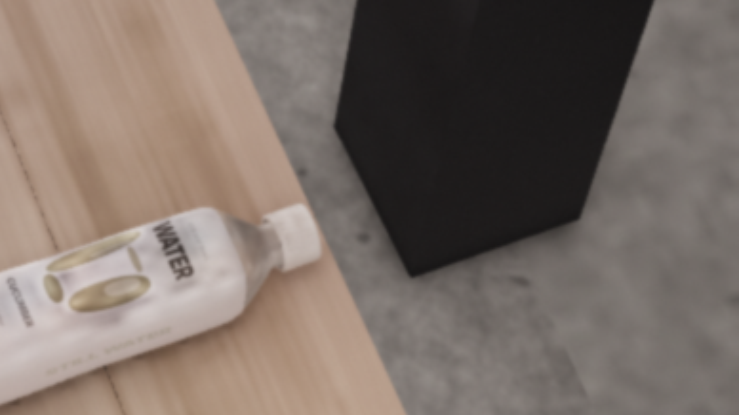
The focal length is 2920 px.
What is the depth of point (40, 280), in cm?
156.7
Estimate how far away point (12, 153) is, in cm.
166.8
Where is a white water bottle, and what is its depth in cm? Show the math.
Position in the image: (58, 318)
Endpoints: (87, 244), (125, 357)
Size in pixels = sqrt((125 - 87)^2 + (357 - 244)^2) = 119 px
Real size: about 6.6 cm
Distance from the camera = focal length * real size / size in pixels = 2920 * 6.6 / 119 = 161.9 cm
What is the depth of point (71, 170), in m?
1.666
